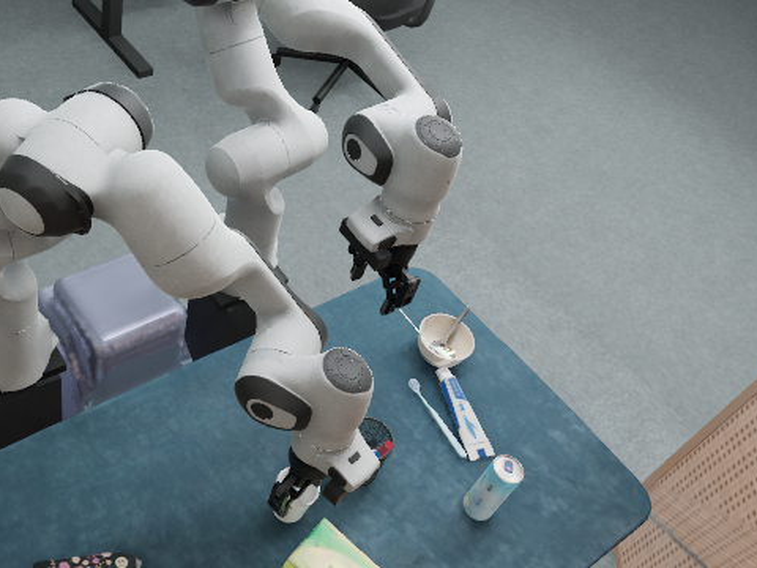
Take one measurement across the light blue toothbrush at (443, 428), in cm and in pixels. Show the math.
True size ≈ 18.4 cm
Edge pixels: (410, 379), (464, 459)
Size in pixels = √((464 − 410)² + (459 − 379)²) = 97 px
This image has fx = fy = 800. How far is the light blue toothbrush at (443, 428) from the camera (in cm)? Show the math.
Depth = focal length × true size ÷ size in pixels = 800 × 18.4 ÷ 97 = 151.8 cm
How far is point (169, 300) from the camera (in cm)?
159.2
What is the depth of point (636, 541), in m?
2.149
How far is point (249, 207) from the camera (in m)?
1.460
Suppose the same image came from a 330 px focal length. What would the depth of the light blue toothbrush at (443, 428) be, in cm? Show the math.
Depth = focal length × true size ÷ size in pixels = 330 × 18.4 ÷ 97 = 62.6 cm
